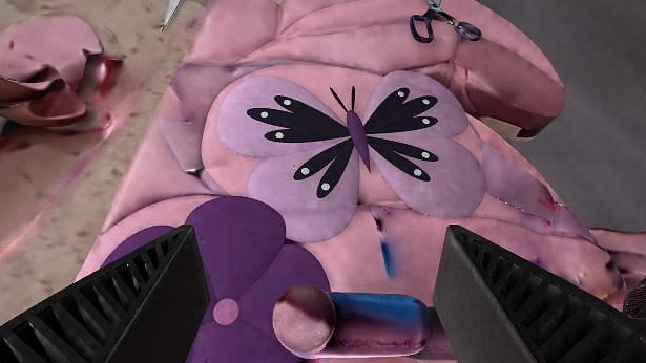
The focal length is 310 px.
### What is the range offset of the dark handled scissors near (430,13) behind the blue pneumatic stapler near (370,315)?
Around 38 centimetres.

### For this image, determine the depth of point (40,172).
Around 46 centimetres.

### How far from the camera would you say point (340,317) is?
Around 19 centimetres.

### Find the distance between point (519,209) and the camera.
Around 39 centimetres.

